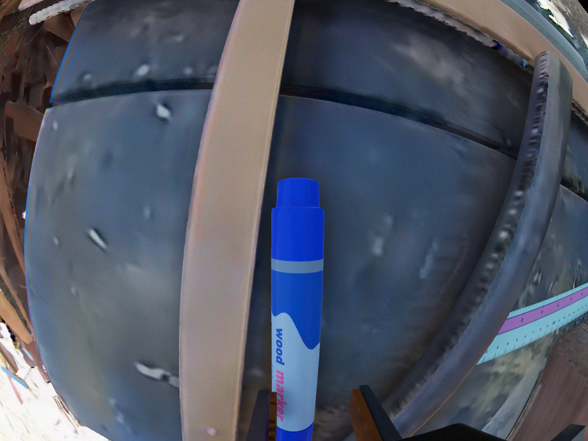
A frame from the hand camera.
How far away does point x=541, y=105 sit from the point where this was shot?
8.2 cm
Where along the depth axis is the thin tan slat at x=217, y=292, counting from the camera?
9.2 cm
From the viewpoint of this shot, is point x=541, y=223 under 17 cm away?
yes
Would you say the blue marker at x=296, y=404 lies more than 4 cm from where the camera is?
yes
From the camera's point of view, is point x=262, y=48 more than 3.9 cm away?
yes
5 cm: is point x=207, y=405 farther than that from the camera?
yes
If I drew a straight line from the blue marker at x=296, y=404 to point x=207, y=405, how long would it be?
4.3 cm
